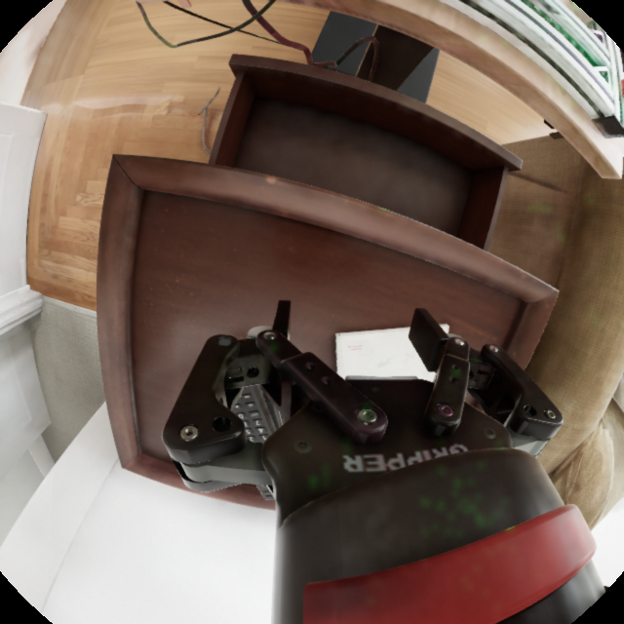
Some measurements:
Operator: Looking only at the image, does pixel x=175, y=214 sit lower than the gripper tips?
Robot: No.
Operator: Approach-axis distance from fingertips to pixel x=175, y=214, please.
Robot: About 0.101 m along the axis.
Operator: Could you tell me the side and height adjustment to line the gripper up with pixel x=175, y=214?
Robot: 0.151 m left and 0.055 m up in the end effector's frame.
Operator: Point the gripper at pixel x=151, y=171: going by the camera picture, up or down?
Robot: Up.
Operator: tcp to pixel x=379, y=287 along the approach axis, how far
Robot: 0.093 m from the fingertips.
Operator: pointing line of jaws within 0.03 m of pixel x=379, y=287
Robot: no
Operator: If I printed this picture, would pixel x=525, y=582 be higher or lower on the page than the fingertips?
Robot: Pixel x=525, y=582 is lower in the picture.
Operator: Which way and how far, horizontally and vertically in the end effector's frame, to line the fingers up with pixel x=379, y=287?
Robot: Aligning the claw with pixel x=379, y=287 in the tool frame takes 0.045 m right and 0.021 m down.
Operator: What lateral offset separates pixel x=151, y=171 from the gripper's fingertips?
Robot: About 0.163 m left.
